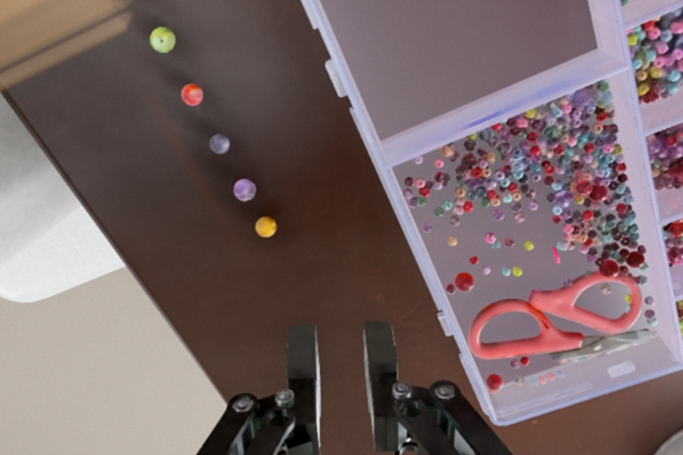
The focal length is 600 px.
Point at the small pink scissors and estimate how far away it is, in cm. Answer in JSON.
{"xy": [588, 344], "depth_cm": 21.6}
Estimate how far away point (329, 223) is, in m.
0.19
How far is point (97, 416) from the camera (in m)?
1.30
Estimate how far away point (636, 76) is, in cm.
16.9
